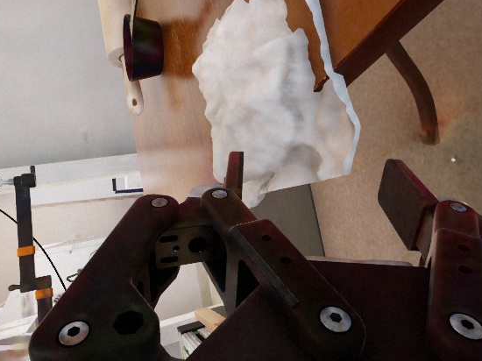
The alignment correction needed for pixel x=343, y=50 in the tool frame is 0.012 m to the right and 0.052 m up.
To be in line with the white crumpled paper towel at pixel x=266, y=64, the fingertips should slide 0.020 m to the left.
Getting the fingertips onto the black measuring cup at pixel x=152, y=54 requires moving 0.145 m to the left, 0.002 m up and 0.298 m forward.
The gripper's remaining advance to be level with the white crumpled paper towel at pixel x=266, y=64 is 0.035 m.
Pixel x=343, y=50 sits 0.157 m from the camera.
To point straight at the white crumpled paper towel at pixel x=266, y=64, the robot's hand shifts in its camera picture up.
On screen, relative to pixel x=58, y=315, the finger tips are higher.
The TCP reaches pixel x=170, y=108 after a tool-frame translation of 0.126 m to the left, 0.061 m down and 0.288 m forward.
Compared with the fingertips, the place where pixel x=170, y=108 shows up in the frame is higher.
